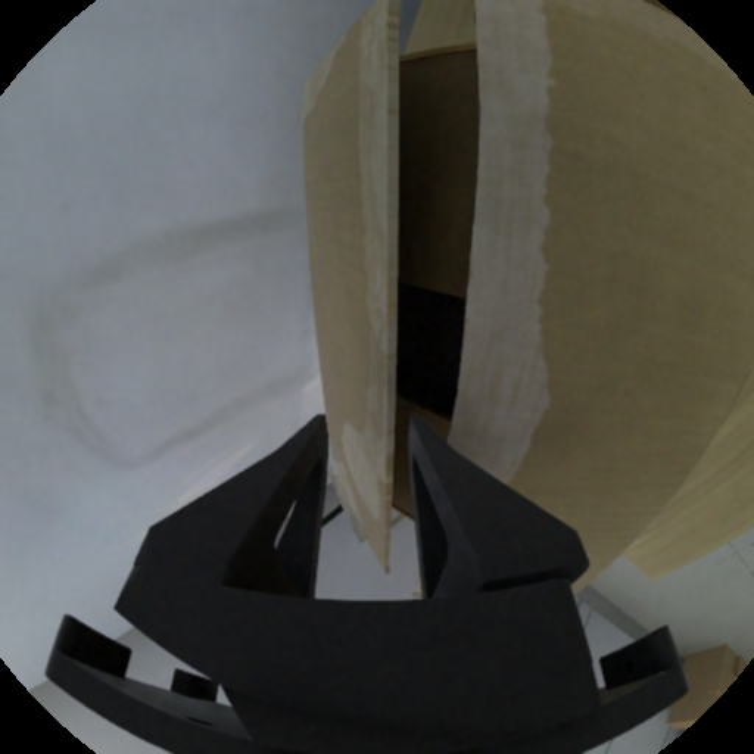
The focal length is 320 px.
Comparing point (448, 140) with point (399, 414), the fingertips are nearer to point (399, 414).
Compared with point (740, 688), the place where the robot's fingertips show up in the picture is higher.
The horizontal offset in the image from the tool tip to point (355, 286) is 0.005 metres to the left.
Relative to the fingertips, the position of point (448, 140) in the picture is higher.
